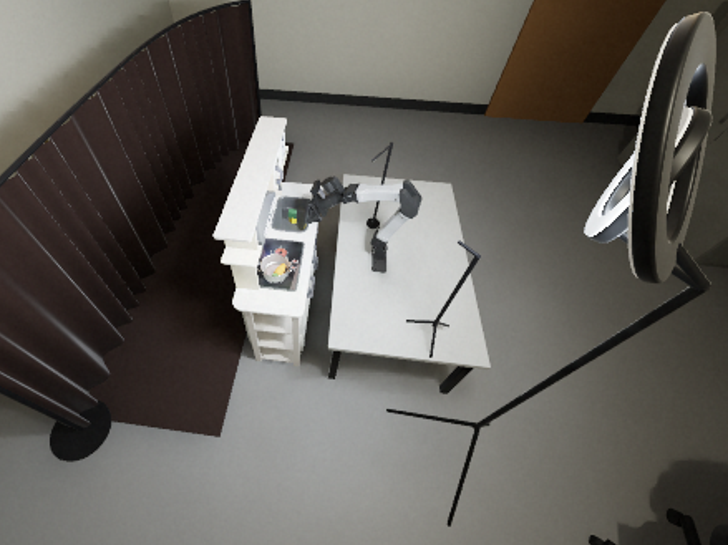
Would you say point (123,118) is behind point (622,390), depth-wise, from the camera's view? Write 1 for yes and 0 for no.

0

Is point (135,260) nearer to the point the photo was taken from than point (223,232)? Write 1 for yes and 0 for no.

0

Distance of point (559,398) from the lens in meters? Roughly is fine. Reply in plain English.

Close to 2.0 m.

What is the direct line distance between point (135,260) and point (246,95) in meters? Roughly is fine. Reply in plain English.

roughly 1.6 m

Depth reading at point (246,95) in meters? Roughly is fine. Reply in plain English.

Looks like 2.5 m.

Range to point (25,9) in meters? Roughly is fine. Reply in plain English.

The depth is 1.3 m.

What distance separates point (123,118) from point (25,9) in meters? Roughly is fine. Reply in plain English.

0.7 m or so.

